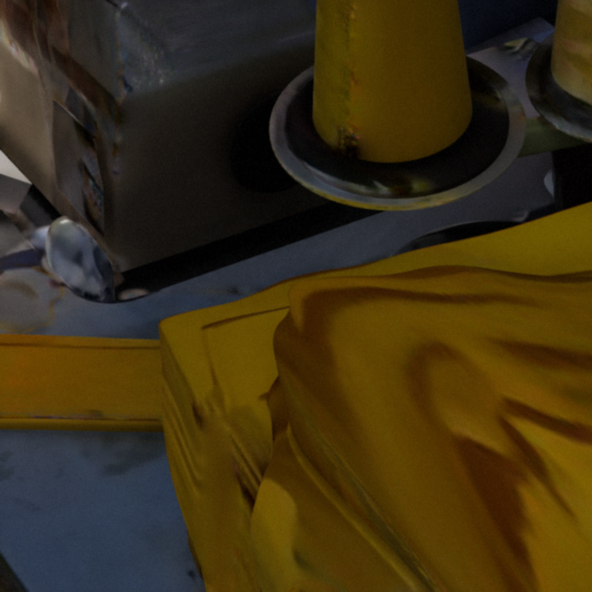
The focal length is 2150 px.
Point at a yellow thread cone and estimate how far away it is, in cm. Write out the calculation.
Position in the image: (409, 72)
Opposite edges: (313, 81), (468, 81)
Size in pixels = 468 - 313 = 155 px
Real size: about 7.0 cm
Distance from the camera = focal length * real size / size in pixels = 2150 * 7.0 / 155 = 97.1 cm
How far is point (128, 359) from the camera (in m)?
1.104
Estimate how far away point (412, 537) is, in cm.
78.2
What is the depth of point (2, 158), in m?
1.228
